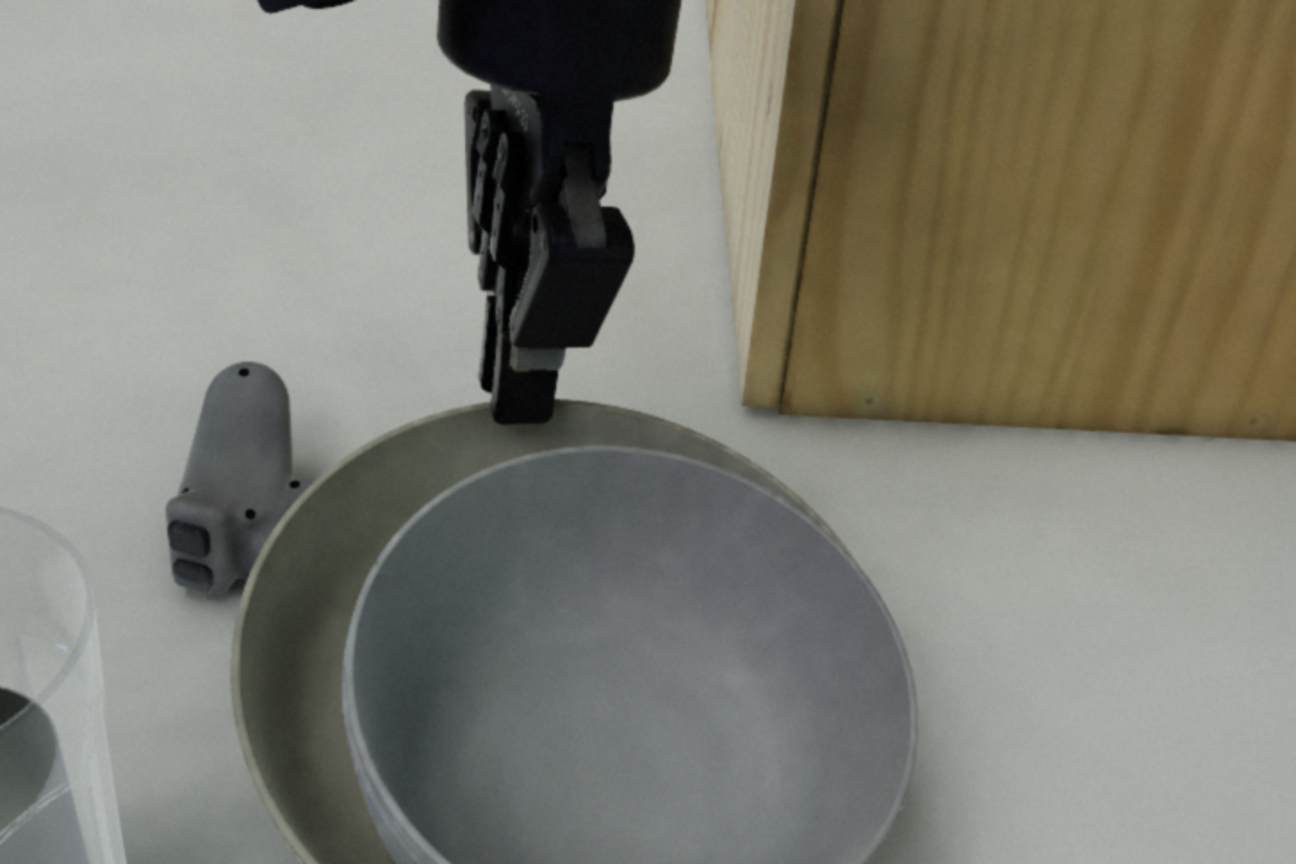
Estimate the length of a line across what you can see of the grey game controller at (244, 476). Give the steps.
Physical size ≈ 9.6 cm
Endpoints: (204, 593), (279, 377)
Size in the image = √((279 − 204)² + (593 − 377)²) = 229 px
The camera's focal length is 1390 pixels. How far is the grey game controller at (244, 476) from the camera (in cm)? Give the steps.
Distance = focal length × physical size ÷ size in the image = 1390 × 9.6 ÷ 229 = 58.3 cm
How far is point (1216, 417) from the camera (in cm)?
67.5
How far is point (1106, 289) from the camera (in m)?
0.627
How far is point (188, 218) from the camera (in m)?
0.757
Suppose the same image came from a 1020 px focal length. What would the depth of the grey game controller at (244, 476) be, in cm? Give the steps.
Distance = focal length × physical size ÷ size in the image = 1020 × 9.6 ÷ 229 = 42.8 cm
